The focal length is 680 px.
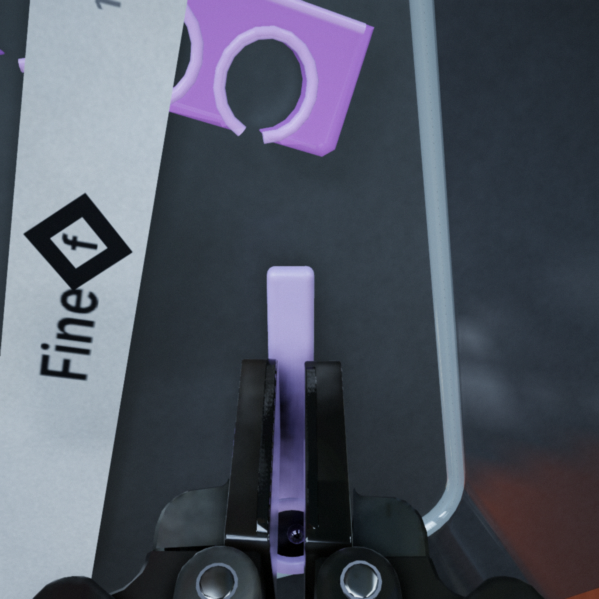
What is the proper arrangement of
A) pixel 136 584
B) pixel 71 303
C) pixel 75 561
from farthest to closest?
pixel 75 561 > pixel 71 303 > pixel 136 584

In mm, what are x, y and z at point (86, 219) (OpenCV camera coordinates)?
(-36, -14, 116)

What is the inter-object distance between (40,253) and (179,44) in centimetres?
4.3

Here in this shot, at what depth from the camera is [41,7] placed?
101mm

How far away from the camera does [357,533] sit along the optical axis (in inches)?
4.10

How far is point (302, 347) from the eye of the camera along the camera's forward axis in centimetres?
13.1

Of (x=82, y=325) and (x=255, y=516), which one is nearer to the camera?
(x=255, y=516)

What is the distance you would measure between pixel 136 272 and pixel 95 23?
41mm

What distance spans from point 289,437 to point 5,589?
0.071m

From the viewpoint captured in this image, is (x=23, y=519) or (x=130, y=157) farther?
(x=23, y=519)

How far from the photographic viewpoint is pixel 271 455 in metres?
0.110

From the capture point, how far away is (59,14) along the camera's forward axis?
0.102 meters

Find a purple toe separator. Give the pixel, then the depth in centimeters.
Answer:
[336, 63], 12.0 centimeters

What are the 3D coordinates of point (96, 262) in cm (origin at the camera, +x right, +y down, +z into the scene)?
(-3.6, -0.7, 11.9)

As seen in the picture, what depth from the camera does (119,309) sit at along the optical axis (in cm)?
12.4

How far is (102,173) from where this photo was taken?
11.3 centimetres

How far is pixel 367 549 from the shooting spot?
9.7 centimetres
